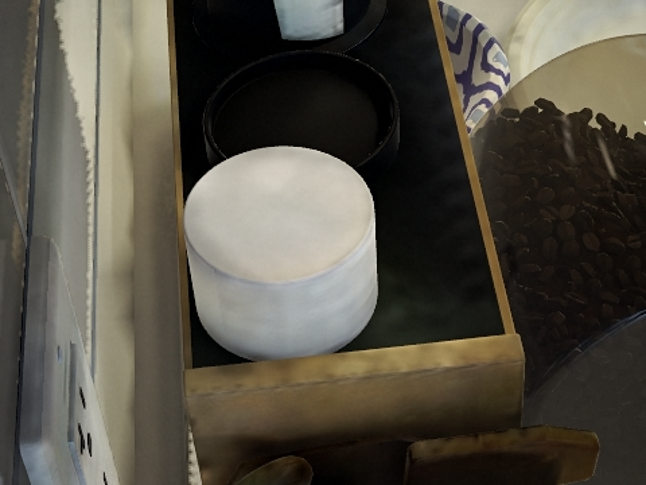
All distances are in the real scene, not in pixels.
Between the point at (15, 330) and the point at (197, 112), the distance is 0.242 meters.
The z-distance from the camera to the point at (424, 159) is 0.603 meters.
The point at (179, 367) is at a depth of 0.664 meters.
